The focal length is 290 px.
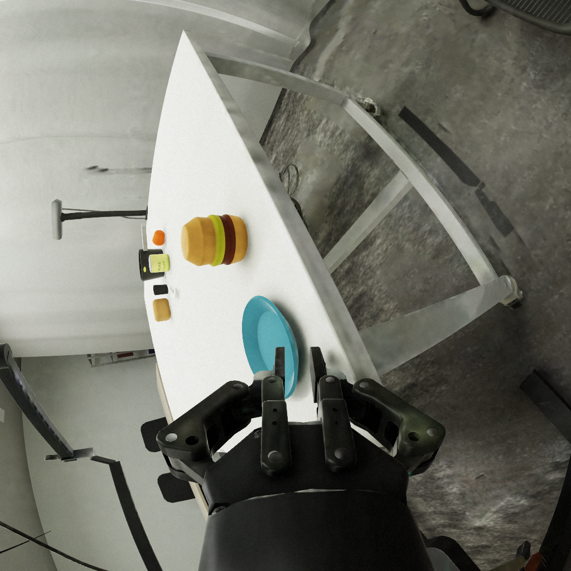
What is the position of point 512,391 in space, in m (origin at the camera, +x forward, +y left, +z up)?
(0.672, -0.730, -0.340)

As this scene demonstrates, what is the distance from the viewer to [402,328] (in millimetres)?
306

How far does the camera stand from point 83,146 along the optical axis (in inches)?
47.94

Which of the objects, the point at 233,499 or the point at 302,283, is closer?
the point at 233,499

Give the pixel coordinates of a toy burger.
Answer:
(219, 241)

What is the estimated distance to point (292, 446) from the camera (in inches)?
4.22

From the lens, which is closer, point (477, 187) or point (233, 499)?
point (233, 499)

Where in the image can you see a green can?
(160, 260)

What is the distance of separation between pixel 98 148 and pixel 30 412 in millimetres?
1620

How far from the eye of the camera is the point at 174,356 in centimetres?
82.0

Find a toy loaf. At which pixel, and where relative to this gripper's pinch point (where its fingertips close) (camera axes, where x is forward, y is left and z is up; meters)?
[164, 315], offset (0.540, 0.342, -0.030)

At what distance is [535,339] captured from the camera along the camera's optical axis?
2.004 ft

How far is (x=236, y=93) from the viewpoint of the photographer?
135.7 cm

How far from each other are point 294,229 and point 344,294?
112.7 cm

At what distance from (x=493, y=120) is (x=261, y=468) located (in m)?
1.02

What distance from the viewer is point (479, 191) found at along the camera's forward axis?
721mm

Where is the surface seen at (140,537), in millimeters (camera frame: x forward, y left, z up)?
(278, 225, -391)

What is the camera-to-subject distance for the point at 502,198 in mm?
660

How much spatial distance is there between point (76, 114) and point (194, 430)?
1.73 meters

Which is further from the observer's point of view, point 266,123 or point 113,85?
point 266,123
